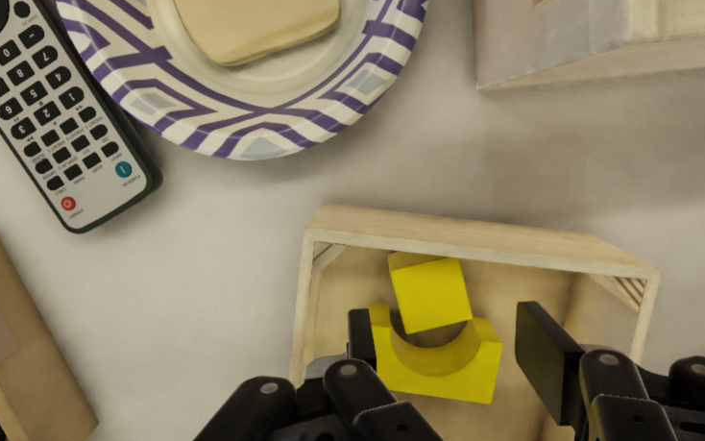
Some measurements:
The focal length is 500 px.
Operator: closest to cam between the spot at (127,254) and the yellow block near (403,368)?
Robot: yellow block near (403,368)
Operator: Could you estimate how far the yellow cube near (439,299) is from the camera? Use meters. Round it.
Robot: 0.21
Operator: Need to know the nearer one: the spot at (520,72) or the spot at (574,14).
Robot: spot at (574,14)
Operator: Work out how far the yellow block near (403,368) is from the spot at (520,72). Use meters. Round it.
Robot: 0.13
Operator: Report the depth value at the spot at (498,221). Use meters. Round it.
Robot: 0.24
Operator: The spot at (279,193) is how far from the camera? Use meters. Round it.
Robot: 0.24
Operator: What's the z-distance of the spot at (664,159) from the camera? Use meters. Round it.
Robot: 0.23
